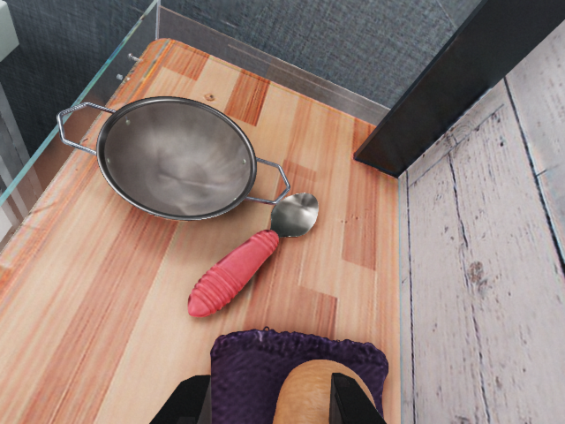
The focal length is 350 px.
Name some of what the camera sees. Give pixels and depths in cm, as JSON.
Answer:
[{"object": "spoon", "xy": [283, 220], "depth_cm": 26.4}, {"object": "metal pan", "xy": [157, 170], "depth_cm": 25.0}]

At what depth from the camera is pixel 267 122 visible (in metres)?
0.313

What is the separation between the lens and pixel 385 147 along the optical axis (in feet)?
1.009

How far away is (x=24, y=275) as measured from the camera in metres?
0.191

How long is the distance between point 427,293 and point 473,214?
0.060 m

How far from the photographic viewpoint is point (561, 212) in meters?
0.165

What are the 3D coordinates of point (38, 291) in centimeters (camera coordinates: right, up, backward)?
(-13.1, -4.3, -18.9)

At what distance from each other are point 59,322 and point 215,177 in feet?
0.434

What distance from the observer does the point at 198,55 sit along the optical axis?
0.328 meters

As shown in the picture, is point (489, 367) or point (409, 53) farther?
point (409, 53)

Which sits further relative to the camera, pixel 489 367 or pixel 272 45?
pixel 272 45

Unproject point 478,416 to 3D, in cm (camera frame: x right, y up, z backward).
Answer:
(9.4, -9.9, -17.0)

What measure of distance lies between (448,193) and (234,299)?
167 mm

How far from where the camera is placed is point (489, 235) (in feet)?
0.664

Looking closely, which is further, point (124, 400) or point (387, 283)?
point (387, 283)

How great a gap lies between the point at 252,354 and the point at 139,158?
15.1cm

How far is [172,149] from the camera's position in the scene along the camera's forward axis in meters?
0.261

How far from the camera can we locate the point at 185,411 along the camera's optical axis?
0.411 feet
